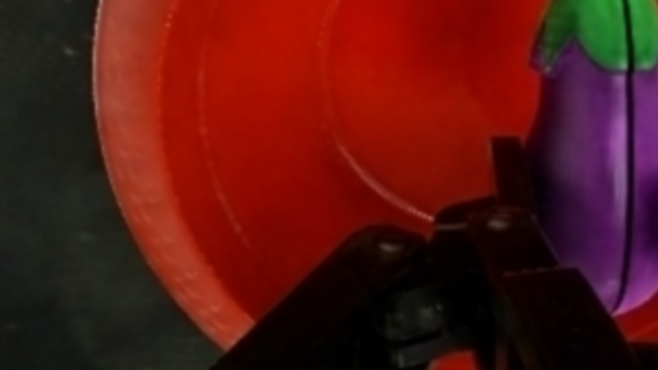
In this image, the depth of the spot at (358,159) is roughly 8.5 inches.
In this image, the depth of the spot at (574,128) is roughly 5.5 inches.
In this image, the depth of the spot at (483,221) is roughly 4.8 inches.
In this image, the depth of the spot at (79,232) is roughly 9.5 inches.
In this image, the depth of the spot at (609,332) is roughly 3.4 inches.
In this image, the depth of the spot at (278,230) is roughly 7.8 inches.
